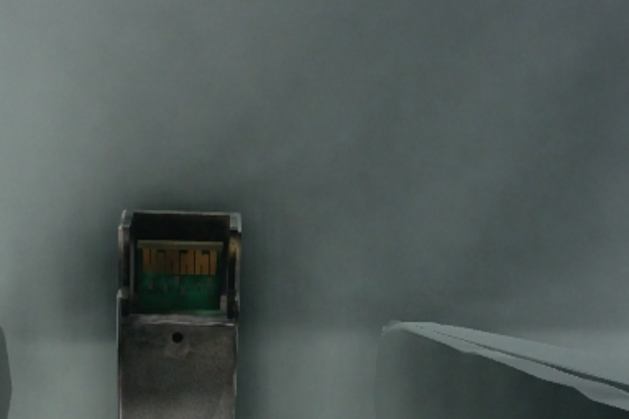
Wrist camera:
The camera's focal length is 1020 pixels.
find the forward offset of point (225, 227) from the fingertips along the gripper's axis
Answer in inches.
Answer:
Roughly 0.5 in.
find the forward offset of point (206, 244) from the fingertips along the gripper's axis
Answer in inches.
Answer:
Roughly 0.4 in.
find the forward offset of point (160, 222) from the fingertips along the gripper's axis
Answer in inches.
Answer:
Roughly 0.5 in.
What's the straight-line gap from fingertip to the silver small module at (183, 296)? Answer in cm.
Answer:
That's about 0.8 cm.
